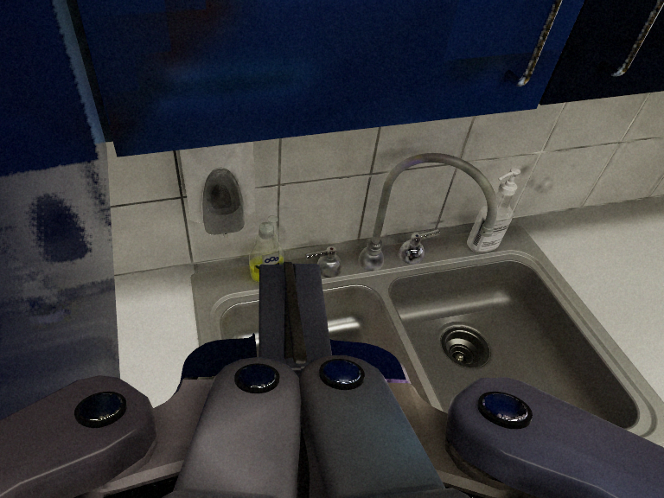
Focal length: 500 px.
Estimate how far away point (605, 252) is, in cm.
118.5
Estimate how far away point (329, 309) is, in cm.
115.5
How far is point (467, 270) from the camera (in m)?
1.162
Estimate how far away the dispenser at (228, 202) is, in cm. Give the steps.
Real span ≈ 7.5 cm
Opposite edges: (202, 202), (243, 202)
Span in the image = 243 - 202 = 41 px
Distance = focal length * real span / span in the image = 500 * 7.5 / 41 = 91.5 cm
